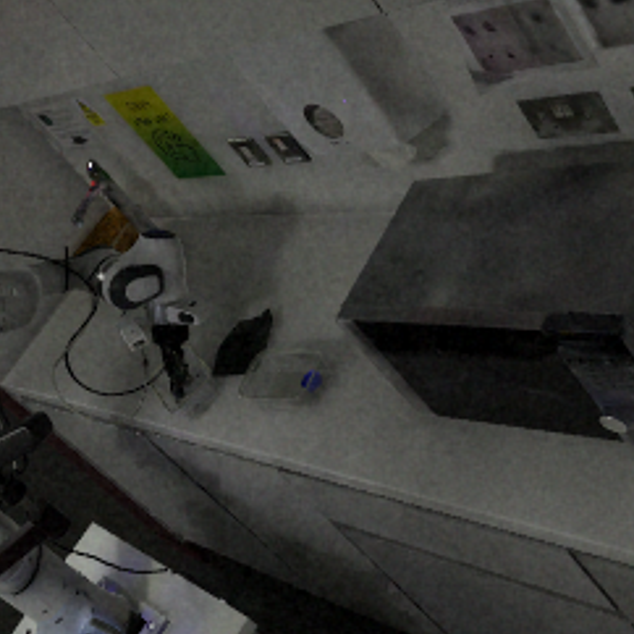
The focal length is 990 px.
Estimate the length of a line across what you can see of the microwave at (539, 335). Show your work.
True size ≈ 37.3 cm
Edges: (526, 429), (564, 165)
Size in pixels = √((564 - 526)² + (429 - 165)²) = 267 px
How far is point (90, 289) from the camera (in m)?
1.863
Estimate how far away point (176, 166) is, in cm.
240.5
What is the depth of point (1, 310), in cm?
168.2
